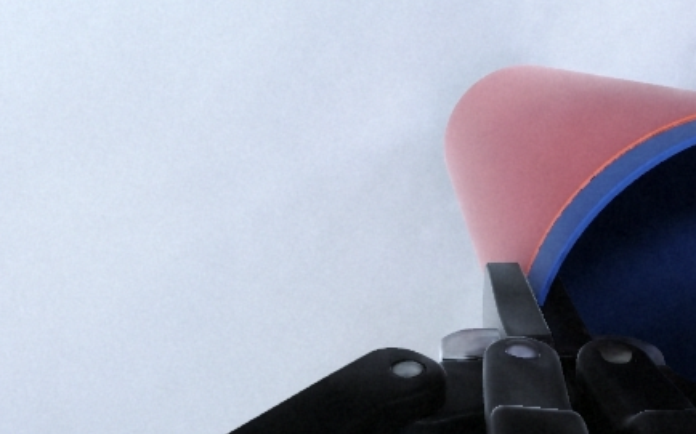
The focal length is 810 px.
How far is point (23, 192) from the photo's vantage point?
336 mm

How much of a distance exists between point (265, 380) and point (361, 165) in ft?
0.353

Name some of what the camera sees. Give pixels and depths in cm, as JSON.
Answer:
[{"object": "red cup", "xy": [536, 128], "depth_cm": 20.3}]

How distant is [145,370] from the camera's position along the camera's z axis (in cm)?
36.3

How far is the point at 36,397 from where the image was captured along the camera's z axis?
0.363m

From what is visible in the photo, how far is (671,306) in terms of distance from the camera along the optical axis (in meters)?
0.238

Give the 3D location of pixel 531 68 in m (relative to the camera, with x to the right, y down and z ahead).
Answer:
(0.064, -0.052, 0.280)

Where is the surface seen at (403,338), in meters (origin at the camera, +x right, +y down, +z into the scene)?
(0.025, 0.055, 0.367)

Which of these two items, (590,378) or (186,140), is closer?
(590,378)

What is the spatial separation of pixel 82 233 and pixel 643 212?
22.2cm

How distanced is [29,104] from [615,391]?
275mm

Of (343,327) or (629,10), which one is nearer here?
(629,10)

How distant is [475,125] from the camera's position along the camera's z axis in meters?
0.257

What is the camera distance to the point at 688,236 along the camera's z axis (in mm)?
247

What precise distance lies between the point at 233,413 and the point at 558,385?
10.88 inches

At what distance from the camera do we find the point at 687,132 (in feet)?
0.479

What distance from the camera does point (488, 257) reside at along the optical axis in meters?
0.199
